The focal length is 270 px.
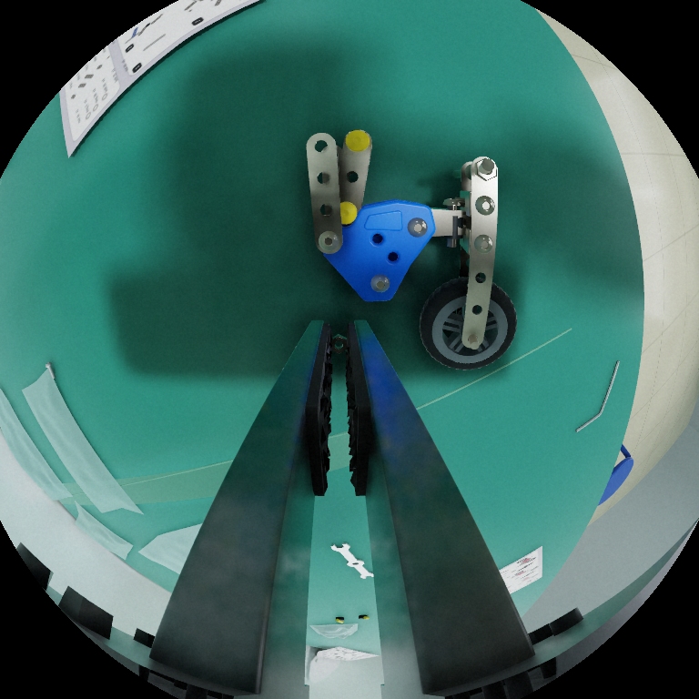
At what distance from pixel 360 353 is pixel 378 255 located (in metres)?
0.03

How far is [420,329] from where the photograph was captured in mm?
90

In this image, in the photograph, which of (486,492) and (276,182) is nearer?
(276,182)

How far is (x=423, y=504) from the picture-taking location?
0.02 metres

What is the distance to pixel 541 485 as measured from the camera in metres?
0.14

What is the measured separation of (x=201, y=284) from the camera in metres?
0.09

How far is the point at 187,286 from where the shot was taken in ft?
0.29

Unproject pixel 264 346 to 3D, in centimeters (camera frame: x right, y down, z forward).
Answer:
(-3.3, -0.1, 9.9)

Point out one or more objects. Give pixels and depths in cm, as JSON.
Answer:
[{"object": "clear plastic bag", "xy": [349, 628], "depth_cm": 25.4}, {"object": "instruction sheet", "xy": [339, 653], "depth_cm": 41.0}]

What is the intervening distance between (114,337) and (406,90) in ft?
0.54

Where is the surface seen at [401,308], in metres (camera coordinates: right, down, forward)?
(0.019, -0.015, 0.096)

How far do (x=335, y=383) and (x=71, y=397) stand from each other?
17.8cm

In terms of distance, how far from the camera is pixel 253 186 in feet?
0.26

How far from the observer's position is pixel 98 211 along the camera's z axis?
0.07 m

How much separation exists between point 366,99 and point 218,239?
0.08 metres

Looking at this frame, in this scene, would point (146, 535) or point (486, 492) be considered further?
point (146, 535)

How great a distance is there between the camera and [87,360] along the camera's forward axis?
0.10 m

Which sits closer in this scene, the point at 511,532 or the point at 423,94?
the point at 423,94
